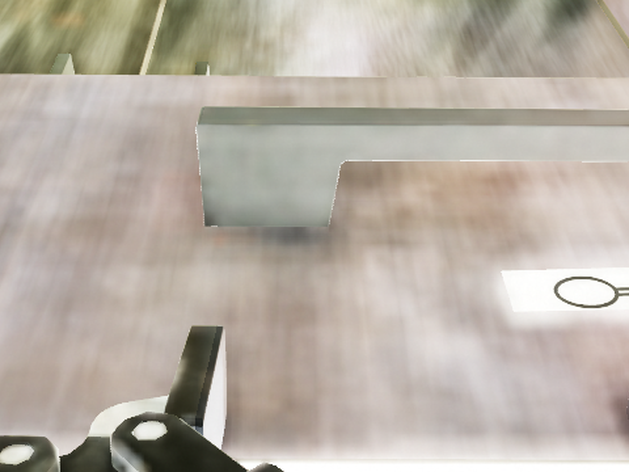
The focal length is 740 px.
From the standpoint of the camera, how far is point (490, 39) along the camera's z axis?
2.160 ft

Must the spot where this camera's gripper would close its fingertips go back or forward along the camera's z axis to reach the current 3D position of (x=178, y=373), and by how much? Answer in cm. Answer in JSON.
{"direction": "back", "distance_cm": 3.9}

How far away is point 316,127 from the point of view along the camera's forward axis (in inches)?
7.01

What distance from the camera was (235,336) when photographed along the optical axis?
0.575ft

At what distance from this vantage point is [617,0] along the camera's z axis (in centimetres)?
71.4

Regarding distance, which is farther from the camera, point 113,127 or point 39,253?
point 113,127

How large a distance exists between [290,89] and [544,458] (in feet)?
0.493

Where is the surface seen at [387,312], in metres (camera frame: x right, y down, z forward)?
(0.018, 0.019, 0.182)

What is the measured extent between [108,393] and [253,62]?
1.606ft

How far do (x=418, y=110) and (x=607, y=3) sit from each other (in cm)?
61.1

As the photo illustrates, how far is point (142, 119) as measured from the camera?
0.787 feet

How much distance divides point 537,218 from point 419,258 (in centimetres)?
3.9

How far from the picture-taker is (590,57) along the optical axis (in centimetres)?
64.2

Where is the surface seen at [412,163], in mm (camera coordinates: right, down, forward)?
(30, -22, 227)

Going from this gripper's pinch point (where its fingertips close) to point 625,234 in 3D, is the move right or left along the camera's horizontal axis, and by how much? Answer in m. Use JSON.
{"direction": "right", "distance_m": 0.061}

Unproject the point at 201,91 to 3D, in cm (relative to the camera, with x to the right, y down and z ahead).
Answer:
(-3.9, -5.0, 25.4)

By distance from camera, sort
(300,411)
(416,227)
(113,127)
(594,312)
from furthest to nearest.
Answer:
(113,127) → (416,227) → (594,312) → (300,411)

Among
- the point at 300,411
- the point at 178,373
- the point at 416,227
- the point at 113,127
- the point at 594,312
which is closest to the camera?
the point at 178,373

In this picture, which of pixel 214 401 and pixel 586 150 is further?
pixel 586 150

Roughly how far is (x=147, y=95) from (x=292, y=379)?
0.418 feet

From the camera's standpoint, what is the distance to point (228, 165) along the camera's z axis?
0.185 meters

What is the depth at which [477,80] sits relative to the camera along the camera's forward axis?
263 millimetres

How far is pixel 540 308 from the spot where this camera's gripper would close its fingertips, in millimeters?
33

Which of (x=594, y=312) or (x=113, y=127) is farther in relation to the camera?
(x=113, y=127)

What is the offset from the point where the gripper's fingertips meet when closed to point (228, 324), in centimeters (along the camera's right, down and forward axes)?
(-4.4, -0.3, 0.7)

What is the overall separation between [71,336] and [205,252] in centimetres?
4.1

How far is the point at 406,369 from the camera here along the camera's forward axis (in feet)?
0.557
